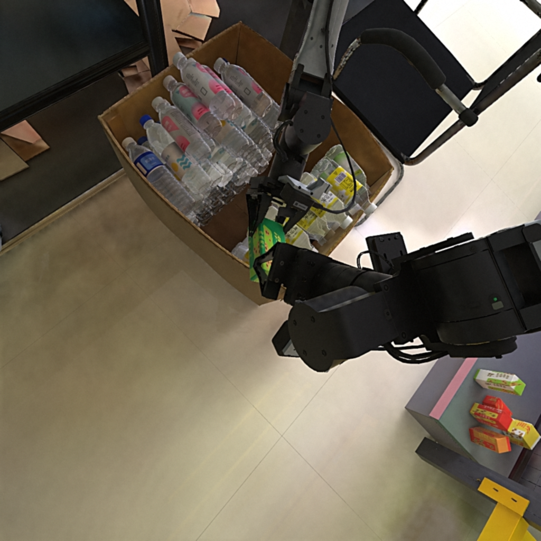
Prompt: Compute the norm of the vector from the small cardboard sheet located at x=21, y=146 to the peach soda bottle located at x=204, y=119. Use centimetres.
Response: 68.3

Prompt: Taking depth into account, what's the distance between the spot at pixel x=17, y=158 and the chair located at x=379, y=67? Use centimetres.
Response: 116.1

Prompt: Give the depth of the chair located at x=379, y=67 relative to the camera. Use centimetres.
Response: 85.5

